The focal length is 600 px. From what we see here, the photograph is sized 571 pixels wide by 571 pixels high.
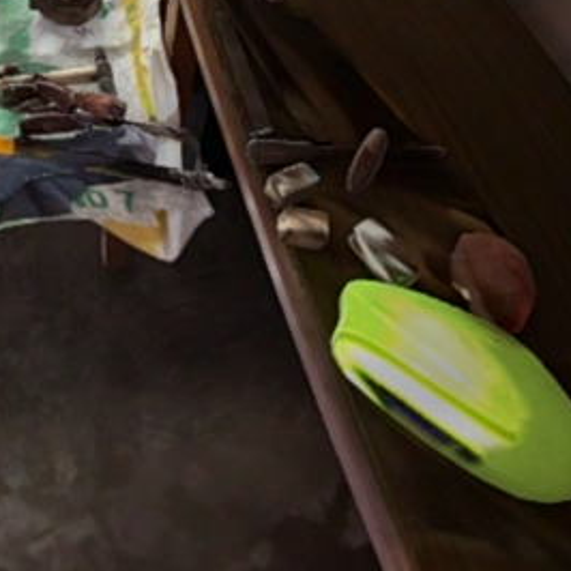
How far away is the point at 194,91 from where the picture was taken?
94.8cm

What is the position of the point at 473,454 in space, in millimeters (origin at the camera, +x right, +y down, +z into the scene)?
(136, 130, 426)

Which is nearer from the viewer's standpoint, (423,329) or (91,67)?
(423,329)

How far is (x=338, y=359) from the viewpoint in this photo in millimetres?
457

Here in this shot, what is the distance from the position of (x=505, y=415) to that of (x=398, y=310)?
0.12 meters

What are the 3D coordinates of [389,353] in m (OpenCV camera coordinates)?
(0.075, 0.051, 0.439)

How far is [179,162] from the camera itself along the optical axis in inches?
32.75

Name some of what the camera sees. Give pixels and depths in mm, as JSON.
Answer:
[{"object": "dark blue rag", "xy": [46, 196], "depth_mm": 736}]

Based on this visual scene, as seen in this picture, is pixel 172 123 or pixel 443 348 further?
pixel 172 123

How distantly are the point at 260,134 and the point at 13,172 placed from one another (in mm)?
384

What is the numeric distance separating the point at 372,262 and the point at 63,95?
523 millimetres

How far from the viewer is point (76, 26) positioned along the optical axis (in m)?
0.90

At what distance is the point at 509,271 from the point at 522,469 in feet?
0.59

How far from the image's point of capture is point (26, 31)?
86.4 centimetres

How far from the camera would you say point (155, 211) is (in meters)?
0.81

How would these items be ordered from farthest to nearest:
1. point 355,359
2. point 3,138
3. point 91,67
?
point 91,67 > point 3,138 > point 355,359

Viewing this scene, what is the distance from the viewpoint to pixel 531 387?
17.63 inches

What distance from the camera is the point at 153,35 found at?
84.6 cm
